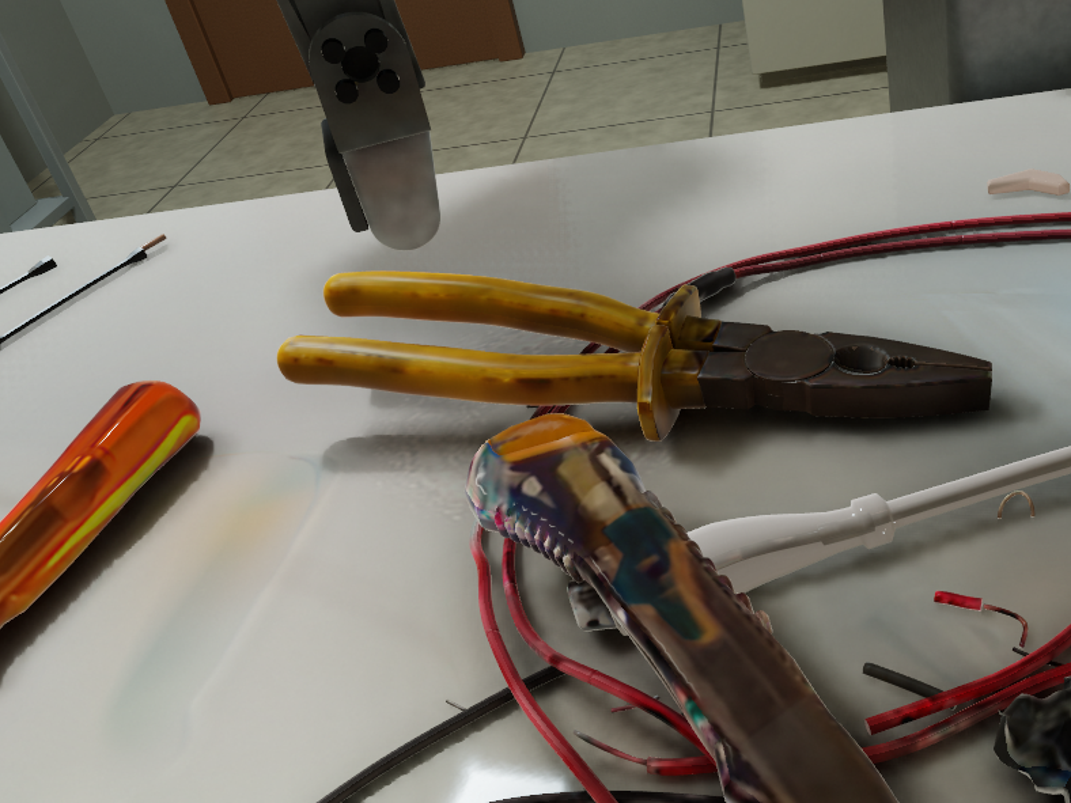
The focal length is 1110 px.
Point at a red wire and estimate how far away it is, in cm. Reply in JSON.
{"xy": [708, 281], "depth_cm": 39.1}
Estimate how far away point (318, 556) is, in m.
0.314
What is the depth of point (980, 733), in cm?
23.1
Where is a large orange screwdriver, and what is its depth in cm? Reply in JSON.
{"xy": [57, 523], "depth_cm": 32.0}
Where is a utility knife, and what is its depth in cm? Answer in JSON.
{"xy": [677, 602], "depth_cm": 24.3}
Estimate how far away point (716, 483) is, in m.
0.312
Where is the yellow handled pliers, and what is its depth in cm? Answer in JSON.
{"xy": [725, 372], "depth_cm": 32.2}
